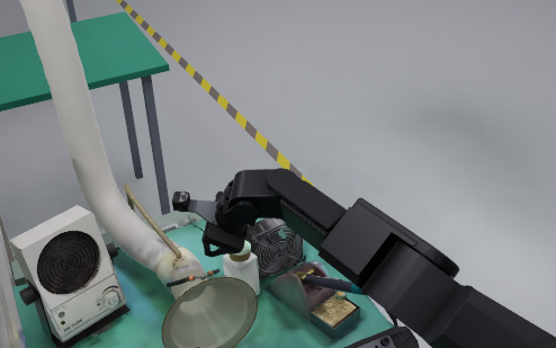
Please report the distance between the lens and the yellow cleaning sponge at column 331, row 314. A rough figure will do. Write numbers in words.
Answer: four feet
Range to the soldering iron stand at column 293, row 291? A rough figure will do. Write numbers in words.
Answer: four feet
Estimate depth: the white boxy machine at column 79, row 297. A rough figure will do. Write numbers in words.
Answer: four feet
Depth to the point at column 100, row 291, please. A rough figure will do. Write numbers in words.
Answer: four feet
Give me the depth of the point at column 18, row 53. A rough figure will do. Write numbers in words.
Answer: eight feet
